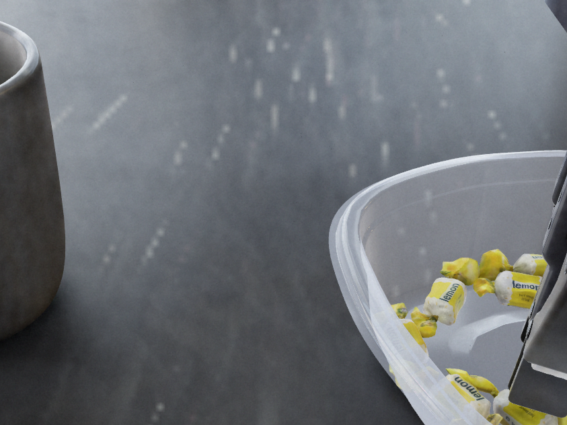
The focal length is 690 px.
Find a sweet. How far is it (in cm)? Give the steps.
Pixel: (457, 271)
Endpoints: (431, 287), (461, 307)
Size in the image = √((461 - 431)² + (307 - 287)²) = 36 px
Real size ≈ 1.6 cm
Distance = focal length · real size / size in the image = 690 · 1.6 / 36 = 30.7 cm
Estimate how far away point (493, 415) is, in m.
0.257
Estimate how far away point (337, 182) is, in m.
0.395
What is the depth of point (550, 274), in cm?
20.2
